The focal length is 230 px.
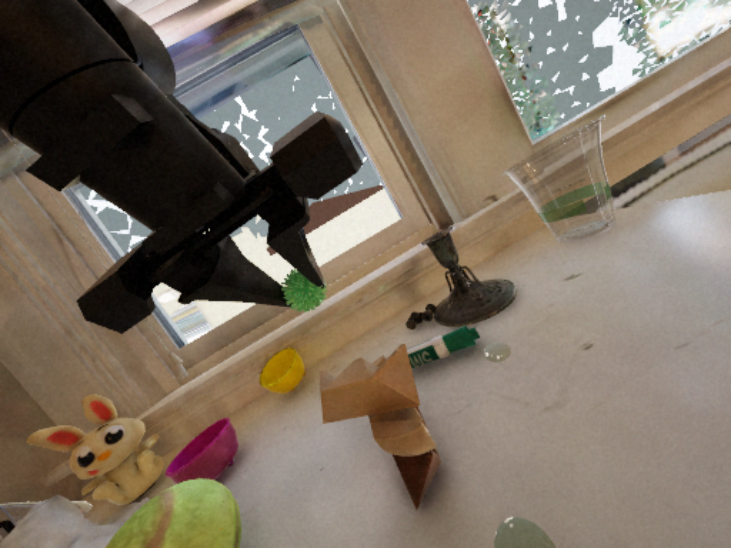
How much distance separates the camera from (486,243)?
1.188 feet

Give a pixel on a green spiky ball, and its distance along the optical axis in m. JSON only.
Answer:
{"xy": [299, 286], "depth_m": 0.186}

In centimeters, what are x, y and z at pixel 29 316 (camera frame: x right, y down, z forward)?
(-47.8, 6.0, 32.2)

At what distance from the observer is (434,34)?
1.118 feet

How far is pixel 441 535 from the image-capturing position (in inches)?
3.77

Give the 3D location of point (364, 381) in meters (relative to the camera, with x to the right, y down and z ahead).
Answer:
(0.000, 0.053, 0.111)

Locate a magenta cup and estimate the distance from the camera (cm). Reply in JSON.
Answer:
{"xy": [217, 441], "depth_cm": 21.9}

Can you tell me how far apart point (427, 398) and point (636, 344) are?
0.123m

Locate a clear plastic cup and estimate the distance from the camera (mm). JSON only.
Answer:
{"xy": [568, 161], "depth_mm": 227}

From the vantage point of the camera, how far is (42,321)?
1.064ft

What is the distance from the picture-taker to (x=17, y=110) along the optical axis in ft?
0.263

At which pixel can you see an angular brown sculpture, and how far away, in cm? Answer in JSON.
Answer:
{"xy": [346, 403], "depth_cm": 12.1}

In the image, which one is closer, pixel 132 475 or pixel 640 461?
pixel 640 461

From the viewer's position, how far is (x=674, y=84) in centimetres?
41.8

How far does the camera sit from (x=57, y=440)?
0.832ft

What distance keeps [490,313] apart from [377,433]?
0.164 m

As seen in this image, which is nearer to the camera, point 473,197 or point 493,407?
point 493,407

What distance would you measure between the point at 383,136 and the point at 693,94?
0.460 meters

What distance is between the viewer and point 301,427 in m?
0.222

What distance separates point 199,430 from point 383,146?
1.809 feet

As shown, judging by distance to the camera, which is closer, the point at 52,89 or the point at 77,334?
the point at 52,89
